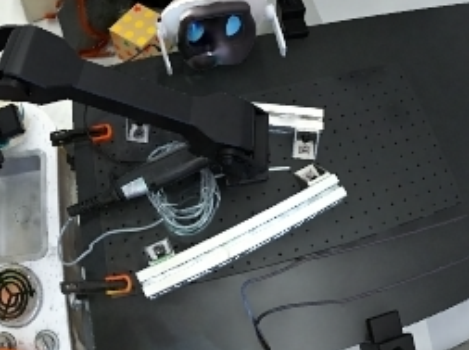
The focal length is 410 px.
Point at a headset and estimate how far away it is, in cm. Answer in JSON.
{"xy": [223, 25], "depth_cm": 70.0}
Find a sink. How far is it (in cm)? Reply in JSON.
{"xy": [23, 189], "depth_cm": 90.3}
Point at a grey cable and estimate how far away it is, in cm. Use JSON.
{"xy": [165, 213], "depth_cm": 62.0}
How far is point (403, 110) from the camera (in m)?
0.69
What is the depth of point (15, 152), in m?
0.88
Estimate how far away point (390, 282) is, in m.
0.56
